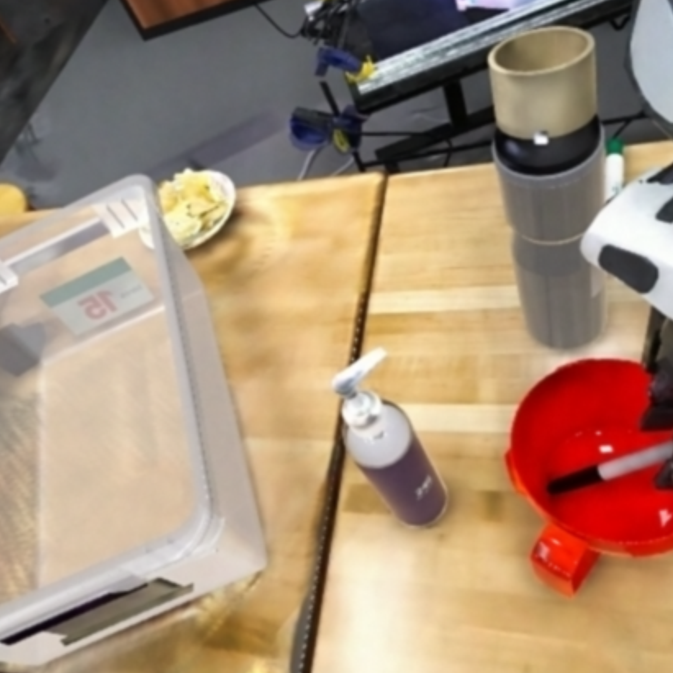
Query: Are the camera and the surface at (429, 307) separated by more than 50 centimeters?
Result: Yes.
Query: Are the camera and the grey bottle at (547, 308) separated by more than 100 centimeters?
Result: No.
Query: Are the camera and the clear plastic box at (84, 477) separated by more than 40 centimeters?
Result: Yes.
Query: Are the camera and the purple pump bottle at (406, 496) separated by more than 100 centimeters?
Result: No.
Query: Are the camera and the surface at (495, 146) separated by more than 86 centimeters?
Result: No.
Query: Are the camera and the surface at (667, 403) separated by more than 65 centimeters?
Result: No.
